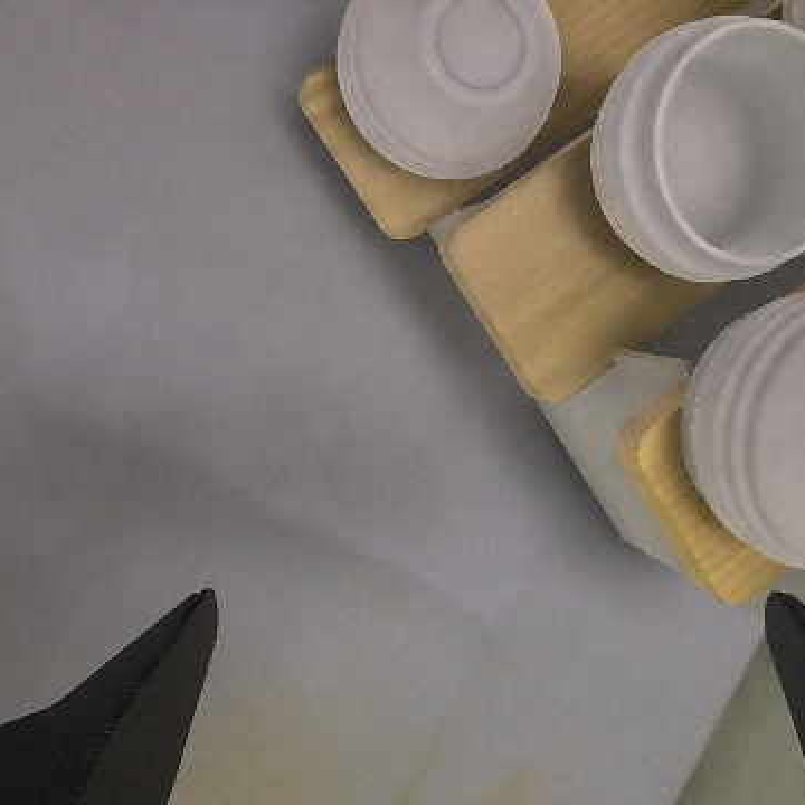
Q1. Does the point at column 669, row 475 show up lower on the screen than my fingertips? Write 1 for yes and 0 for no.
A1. 0

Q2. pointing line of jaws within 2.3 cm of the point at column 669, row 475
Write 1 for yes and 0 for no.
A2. 0

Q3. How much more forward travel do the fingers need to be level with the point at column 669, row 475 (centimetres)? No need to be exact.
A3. about 8 cm

